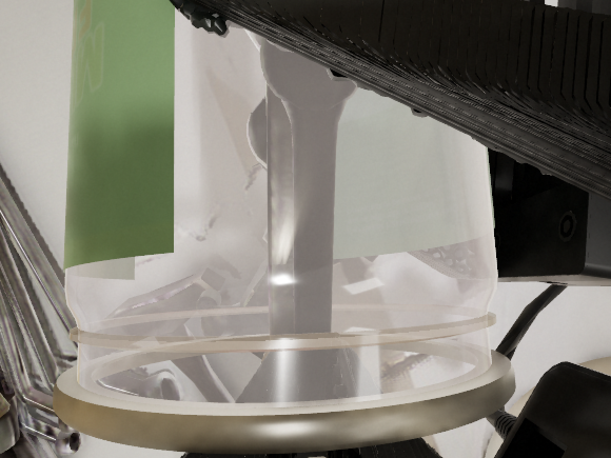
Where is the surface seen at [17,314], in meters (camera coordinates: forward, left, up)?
(0.242, 0.163, -0.048)

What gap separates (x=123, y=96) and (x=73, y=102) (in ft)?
0.06

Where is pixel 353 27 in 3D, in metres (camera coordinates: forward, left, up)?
(0.048, -0.005, 0.022)

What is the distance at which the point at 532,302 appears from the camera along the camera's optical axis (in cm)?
19.2

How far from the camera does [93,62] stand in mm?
65

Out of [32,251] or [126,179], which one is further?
[32,251]

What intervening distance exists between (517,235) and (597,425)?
0.174 feet

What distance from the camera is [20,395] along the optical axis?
0.26m

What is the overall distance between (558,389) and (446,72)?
0.08 metres

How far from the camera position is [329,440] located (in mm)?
49

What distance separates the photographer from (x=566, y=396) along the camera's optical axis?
0.09 metres

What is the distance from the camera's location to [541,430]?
90 mm

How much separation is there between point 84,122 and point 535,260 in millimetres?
100

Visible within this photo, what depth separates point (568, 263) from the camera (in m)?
0.09

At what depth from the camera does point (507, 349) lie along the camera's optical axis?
0.553 ft

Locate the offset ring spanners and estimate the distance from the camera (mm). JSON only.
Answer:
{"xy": [52, 289], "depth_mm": 239}

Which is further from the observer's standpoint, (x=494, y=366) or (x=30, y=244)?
(x=30, y=244)

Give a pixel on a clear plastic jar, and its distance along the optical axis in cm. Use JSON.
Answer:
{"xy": [213, 290], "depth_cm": 5.2}
